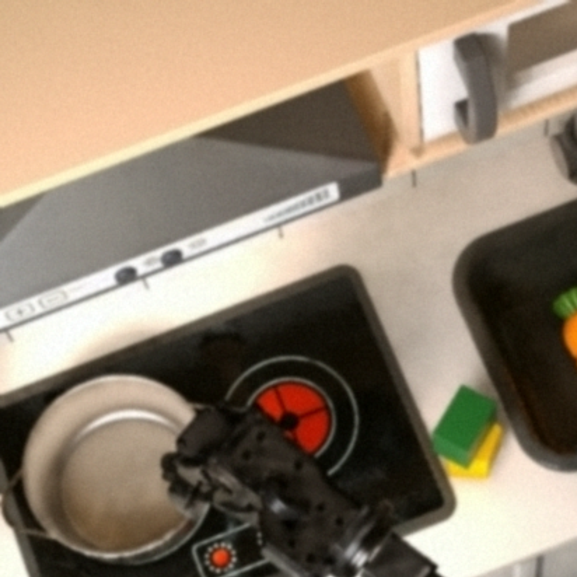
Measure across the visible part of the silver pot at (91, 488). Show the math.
Physical size ≈ 12.2 cm
Edges: (84, 554), (148, 378)
Apparent size = √((148 - 84)² + (554 - 378)²) = 187 px
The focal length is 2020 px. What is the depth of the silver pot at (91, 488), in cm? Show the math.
Depth = focal length × physical size / apparent size = 2020 × 12.2 / 187 = 131.8 cm
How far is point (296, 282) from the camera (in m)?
1.38
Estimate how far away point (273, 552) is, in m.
1.01
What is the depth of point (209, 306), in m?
1.39
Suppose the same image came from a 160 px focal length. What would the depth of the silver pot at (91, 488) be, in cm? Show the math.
Depth = focal length × physical size / apparent size = 160 × 12.2 / 187 = 10.4 cm
